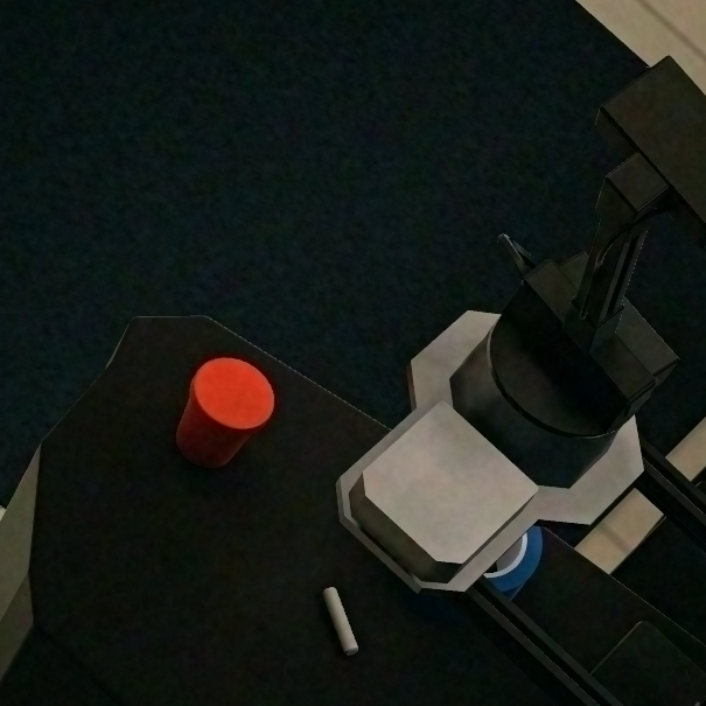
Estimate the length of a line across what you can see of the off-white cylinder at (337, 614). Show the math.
Actual size ≈ 4.9 cm
Edge pixels: (327, 588), (352, 654)
Size in pixels = √((352 - 327)² + (654 - 588)²) = 71 px
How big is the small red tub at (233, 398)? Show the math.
Actual size ≈ 7.9 cm
Edge pixels: (179, 449), (258, 369)
Size in pixels = √((258 - 179)² + (449 - 369)²) = 112 px
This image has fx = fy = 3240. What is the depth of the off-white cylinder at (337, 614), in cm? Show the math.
Distance from the camera = focal length · actual size / size in pixels = 3240 · 4.9 / 71 = 223.6 cm
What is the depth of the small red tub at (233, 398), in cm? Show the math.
Distance from the camera = focal length · actual size / size in pixels = 3240 · 7.9 / 112 = 228.5 cm
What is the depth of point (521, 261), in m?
1.979
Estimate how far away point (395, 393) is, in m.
3.036
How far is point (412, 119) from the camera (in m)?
3.230
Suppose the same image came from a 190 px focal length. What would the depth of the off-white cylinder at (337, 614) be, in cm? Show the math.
Distance from the camera = focal length · actual size / size in pixels = 190 · 4.9 / 71 = 13.1 cm
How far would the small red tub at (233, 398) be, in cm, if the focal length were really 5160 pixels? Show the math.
Distance from the camera = focal length · actual size / size in pixels = 5160 · 7.9 / 112 = 364.0 cm
